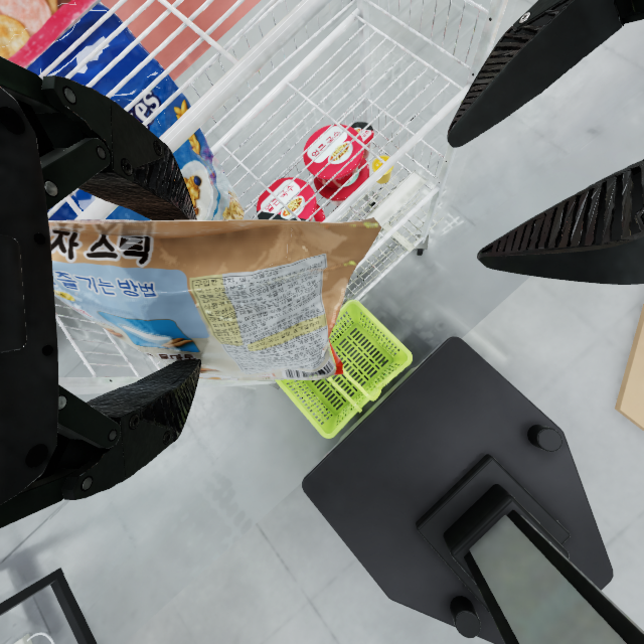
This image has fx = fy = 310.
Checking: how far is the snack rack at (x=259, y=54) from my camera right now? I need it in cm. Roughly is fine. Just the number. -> 23
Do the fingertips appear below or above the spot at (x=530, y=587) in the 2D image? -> above
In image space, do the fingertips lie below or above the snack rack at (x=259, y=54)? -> below
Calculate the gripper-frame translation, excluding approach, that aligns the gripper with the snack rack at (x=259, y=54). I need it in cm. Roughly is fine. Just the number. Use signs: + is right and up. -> [3, 18]
